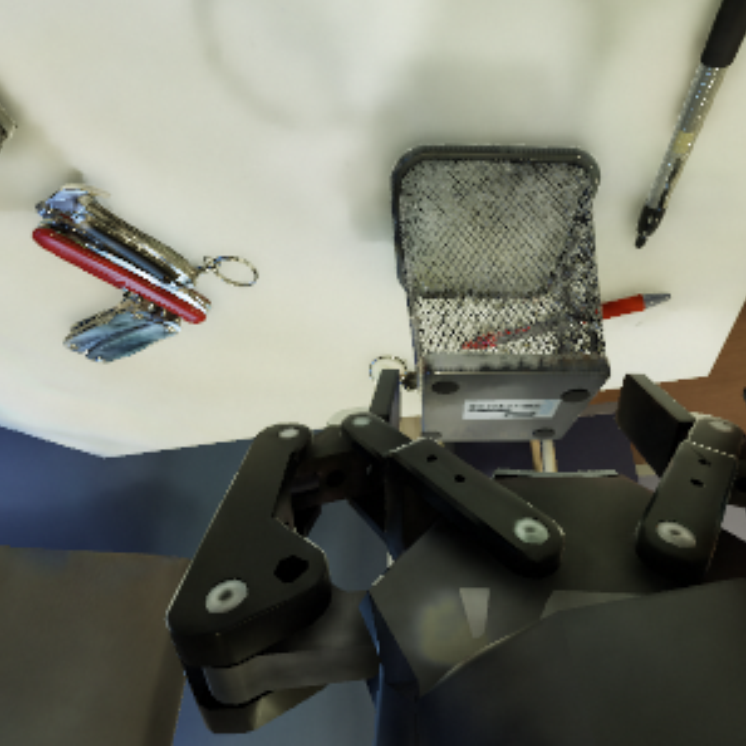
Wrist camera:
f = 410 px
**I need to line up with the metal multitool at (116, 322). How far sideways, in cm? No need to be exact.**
Left: 24 cm.

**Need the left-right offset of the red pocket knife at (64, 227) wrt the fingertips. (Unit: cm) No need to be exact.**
Left: 22 cm.

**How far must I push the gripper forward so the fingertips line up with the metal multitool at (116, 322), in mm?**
107 mm.

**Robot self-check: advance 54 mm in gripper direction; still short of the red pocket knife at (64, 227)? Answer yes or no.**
Yes.

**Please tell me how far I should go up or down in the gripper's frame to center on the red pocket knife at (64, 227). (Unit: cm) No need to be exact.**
Up: 6 cm.

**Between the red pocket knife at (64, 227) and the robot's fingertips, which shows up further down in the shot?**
The robot's fingertips.

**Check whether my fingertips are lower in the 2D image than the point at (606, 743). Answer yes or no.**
No.

